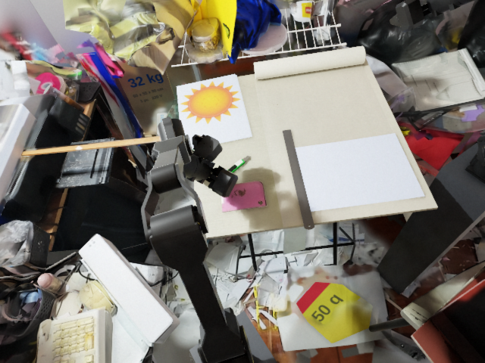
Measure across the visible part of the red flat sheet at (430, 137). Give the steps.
True span ≈ 21.7 cm
Opposite edges: (410, 123), (451, 153)
Span in the image = √((451 − 410)² + (153 − 123)²) = 51 px
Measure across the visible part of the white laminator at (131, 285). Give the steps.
True span ≈ 8.5 cm
Opposite edges: (116, 299), (142, 276)
Span in the image = √((142 − 116)² + (299 − 276)²) = 35 px
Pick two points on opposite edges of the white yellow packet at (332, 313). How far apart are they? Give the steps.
True span ≈ 23.1 cm
Opposite edges: (317, 330), (352, 292)
Span in the image = √((352 − 317)² + (330 − 292)²) = 52 px
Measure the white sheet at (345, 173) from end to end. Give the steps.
True span ≈ 28.7 cm
Opposite edges: (303, 180), (409, 164)
Span in the image = √((409 − 303)² + (180 − 164)²) = 107 px
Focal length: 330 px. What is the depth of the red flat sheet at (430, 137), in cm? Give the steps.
Distance = focal length × true span ÷ span in the image = 330 × 21.7 ÷ 51 = 140.4 cm
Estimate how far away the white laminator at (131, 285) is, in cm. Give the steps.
Distance = focal length × true span ÷ span in the image = 330 × 8.5 ÷ 35 = 80.1 cm
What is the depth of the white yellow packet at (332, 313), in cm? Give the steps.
Distance = focal length × true span ÷ span in the image = 330 × 23.1 ÷ 52 = 146.6 cm
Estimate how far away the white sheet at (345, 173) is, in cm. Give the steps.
Distance = focal length × true span ÷ span in the image = 330 × 28.7 ÷ 107 = 88.5 cm
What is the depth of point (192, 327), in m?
1.473
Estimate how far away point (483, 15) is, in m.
1.428
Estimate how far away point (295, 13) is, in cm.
116.1
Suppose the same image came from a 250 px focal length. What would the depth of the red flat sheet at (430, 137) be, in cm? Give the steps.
Distance = focal length × true span ÷ span in the image = 250 × 21.7 ÷ 51 = 106.4 cm
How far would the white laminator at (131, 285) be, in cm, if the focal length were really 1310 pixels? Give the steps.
Distance = focal length × true span ÷ span in the image = 1310 × 8.5 ÷ 35 = 318.1 cm
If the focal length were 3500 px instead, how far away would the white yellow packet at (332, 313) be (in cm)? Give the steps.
Distance = focal length × true span ÷ span in the image = 3500 × 23.1 ÷ 52 = 1554.8 cm
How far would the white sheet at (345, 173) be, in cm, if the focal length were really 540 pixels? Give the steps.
Distance = focal length × true span ÷ span in the image = 540 × 28.7 ÷ 107 = 144.8 cm
